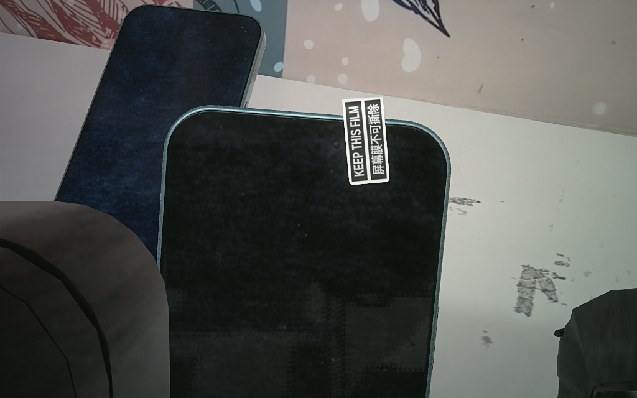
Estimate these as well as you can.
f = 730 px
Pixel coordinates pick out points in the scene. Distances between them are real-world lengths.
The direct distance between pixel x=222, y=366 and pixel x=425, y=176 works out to 7 cm.
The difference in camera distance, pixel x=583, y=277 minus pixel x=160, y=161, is 10 cm.
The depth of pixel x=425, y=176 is 18 cm.
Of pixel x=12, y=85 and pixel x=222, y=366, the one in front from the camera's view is pixel x=222, y=366.
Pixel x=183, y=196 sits 18 cm from the camera.
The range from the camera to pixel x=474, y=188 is 49 cm.
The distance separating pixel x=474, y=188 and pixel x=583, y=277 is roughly 10 cm.
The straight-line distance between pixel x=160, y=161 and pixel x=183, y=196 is 14 cm.
